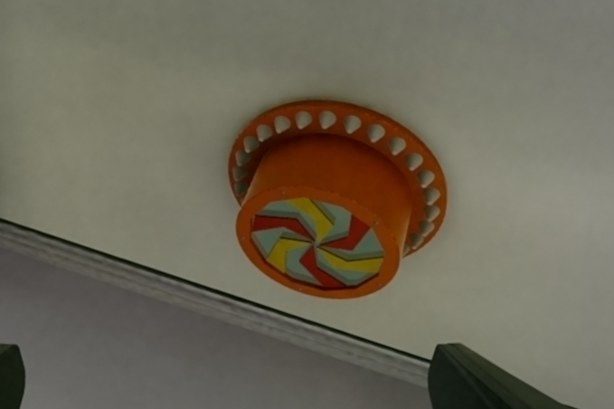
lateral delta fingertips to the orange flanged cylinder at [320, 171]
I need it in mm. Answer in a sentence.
To line the gripper up with the orange flanged cylinder at [320, 171], it needs to move 31 mm right.
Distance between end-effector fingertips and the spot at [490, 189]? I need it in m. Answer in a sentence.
Right now, the spot at [490, 189] is 0.137 m from the gripper tips.
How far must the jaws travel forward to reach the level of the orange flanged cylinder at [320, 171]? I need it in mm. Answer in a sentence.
The approach depth from the fingertips to the orange flanged cylinder at [320, 171] is about 86 mm.
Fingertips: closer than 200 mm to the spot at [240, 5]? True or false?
true
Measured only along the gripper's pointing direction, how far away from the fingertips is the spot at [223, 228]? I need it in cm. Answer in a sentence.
In the gripper's forward direction, the gap from the tips to the spot at [223, 228] measures 12.1 cm.
